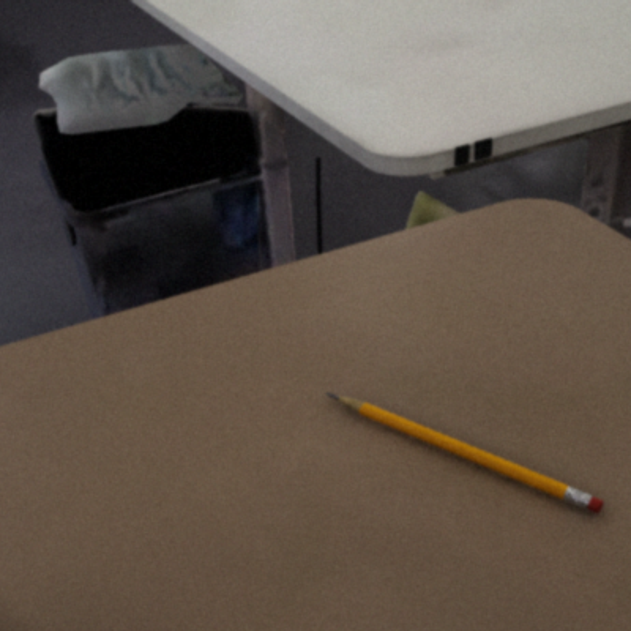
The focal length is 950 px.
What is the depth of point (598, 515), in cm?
45.2
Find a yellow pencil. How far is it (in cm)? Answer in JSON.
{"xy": [565, 491], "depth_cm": 45.8}
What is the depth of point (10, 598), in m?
0.45
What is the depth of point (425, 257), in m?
0.67
